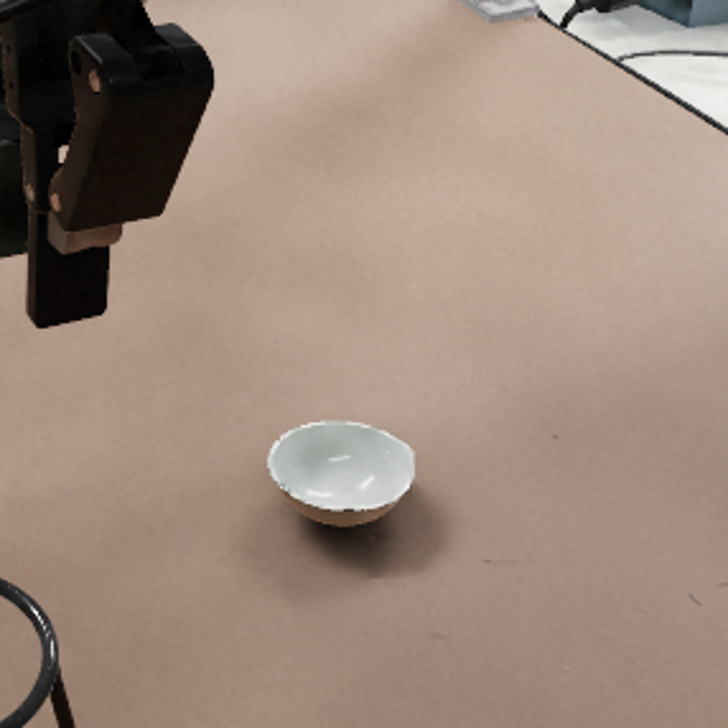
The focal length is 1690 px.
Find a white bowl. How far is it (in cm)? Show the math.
Location: (347, 462)
Opposite edges: (272, 474), (414, 474)
Size in pixels = 414 - 272 = 142 px
Physical size ≈ 6.5 cm
Depth = focal length * physical size / size in pixels = 1690 * 6.5 / 142 = 77.4 cm
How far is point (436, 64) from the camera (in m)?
1.199
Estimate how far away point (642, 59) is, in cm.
122.8
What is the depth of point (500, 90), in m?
1.166
